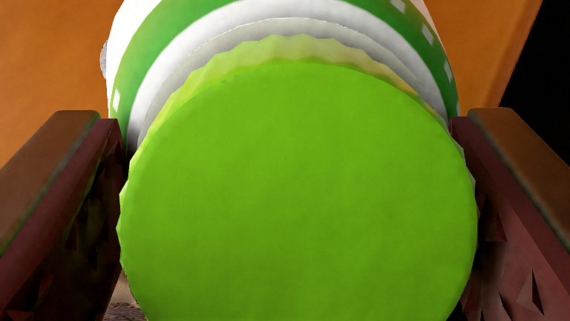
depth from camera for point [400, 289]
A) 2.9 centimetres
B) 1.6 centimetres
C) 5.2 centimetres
C)
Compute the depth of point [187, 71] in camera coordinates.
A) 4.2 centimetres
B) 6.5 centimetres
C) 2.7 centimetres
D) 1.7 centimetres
B)
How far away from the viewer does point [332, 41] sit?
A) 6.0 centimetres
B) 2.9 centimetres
A)
